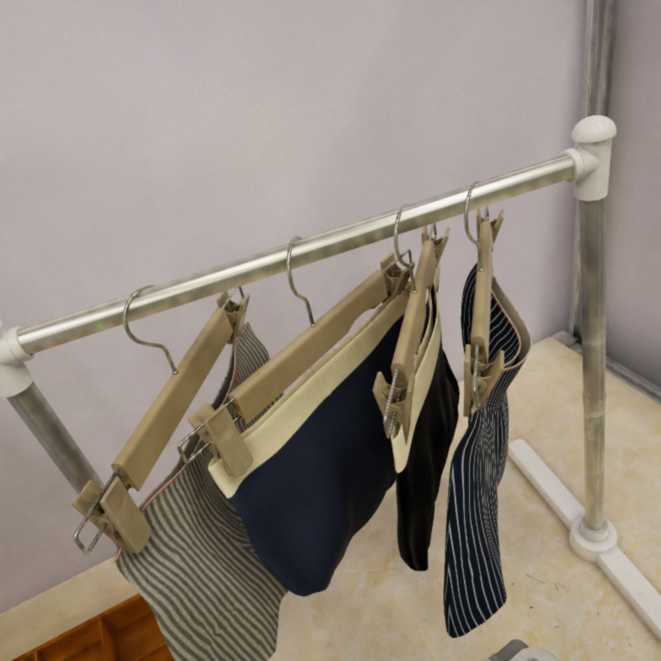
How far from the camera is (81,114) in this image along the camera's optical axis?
593 millimetres

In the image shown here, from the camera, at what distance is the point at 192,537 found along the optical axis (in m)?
0.43

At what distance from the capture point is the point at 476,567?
46.9cm

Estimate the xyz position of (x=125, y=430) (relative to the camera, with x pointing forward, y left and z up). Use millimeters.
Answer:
(793, 294, -144)

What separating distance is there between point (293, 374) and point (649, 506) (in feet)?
2.00

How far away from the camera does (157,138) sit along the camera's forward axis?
63.6 centimetres

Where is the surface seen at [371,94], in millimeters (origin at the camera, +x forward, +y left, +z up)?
(721, -53, 308)

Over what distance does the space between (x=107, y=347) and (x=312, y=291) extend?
29.4 cm

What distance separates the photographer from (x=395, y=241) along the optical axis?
0.41 m

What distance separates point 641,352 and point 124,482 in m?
0.95

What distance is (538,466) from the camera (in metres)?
0.83

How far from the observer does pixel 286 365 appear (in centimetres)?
43.2

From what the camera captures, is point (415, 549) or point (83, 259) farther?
point (83, 259)

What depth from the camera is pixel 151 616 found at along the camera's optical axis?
2.551 ft

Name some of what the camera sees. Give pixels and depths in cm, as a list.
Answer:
- hanger (402, 366): 39.2 cm

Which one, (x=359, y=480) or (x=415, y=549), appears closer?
(x=415, y=549)

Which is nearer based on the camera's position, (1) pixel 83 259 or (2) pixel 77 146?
(2) pixel 77 146

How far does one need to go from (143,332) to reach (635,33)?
2.615ft
